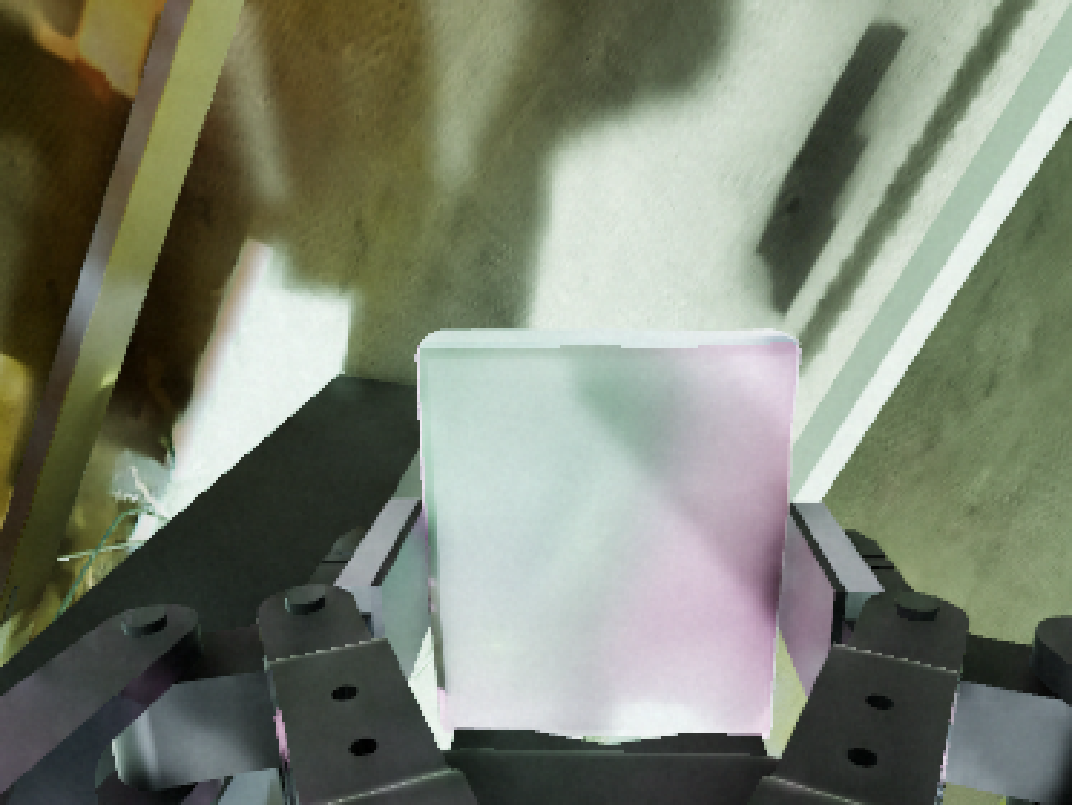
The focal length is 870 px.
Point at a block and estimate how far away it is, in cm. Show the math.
Pixel: (550, 541)
Edge pixels: (607, 328), (607, 736)
Apparent size = 736 − 328 = 408 px
Physical size ≈ 7.2 cm
Depth = focal length × physical size ÷ apparent size = 870 × 7.2 ÷ 408 = 15.4 cm
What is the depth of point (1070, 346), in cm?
102.8
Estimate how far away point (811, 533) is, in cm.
13.3
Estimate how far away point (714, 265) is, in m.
1.01
